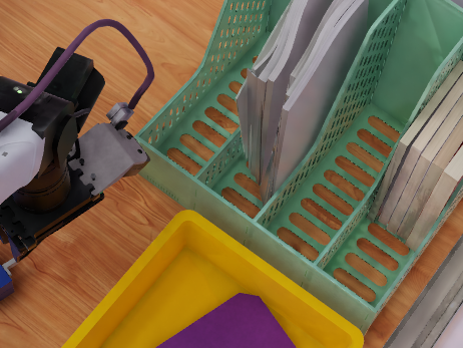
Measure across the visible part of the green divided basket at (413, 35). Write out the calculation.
Physical size ≈ 34.1 cm
Edge pixels: (210, 37), (458, 202)
Size in pixels = √((458 − 210)² + (202 − 37)²) = 298 px
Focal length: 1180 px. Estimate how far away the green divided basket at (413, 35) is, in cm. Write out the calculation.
Depth = focal length × physical size / size in pixels = 1180 × 34.1 / 298 = 135.0 cm
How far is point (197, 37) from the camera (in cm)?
148.9
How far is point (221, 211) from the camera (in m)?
1.308
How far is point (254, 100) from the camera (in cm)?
120.6
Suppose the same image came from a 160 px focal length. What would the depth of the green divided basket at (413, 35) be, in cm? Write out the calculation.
Depth = focal length × physical size / size in pixels = 160 × 34.1 / 298 = 18.3 cm
